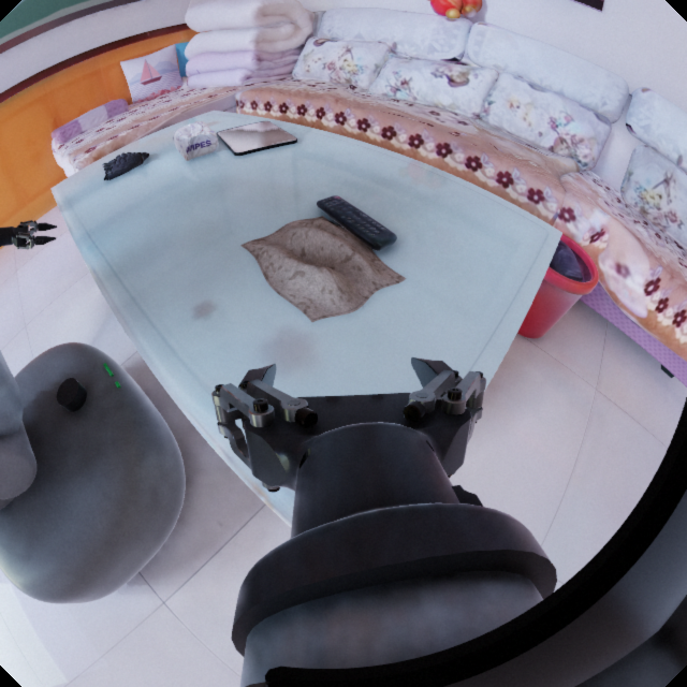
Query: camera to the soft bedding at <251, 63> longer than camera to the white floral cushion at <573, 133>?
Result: Yep.
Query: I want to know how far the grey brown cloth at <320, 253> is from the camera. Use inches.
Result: 16.6
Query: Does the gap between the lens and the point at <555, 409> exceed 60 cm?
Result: Yep.
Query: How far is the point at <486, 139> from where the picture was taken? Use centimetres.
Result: 96.2
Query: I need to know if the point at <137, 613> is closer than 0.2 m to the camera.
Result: Nope.
